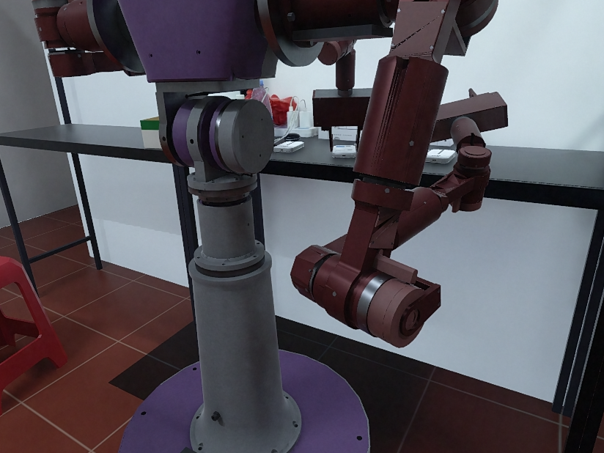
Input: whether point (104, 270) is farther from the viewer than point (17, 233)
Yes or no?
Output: yes
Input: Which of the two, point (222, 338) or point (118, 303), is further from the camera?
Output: Point (118, 303).
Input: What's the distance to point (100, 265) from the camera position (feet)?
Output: Around 8.0 feet.
